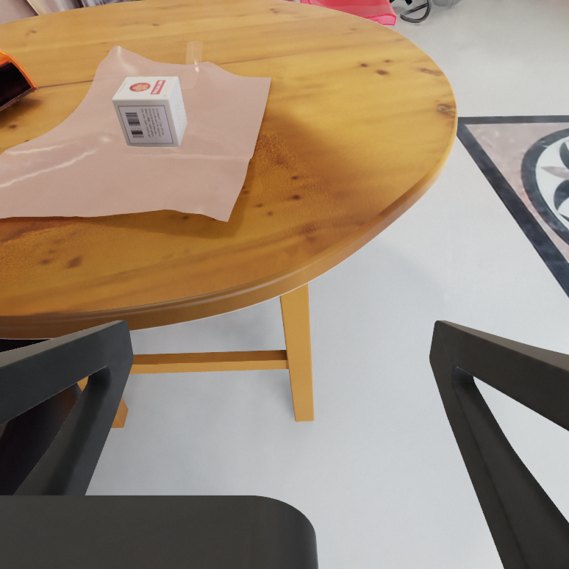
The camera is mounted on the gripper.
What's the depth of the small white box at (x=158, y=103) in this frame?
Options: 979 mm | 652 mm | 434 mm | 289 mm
289 mm
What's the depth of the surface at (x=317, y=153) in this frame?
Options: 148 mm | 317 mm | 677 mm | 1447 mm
317 mm
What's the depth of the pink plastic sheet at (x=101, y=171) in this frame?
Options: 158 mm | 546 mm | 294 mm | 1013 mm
294 mm
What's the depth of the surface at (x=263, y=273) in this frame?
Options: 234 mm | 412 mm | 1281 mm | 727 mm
234 mm
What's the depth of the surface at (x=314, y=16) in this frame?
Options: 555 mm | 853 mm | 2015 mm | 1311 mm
555 mm
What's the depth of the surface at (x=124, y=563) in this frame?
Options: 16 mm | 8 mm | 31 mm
31 mm
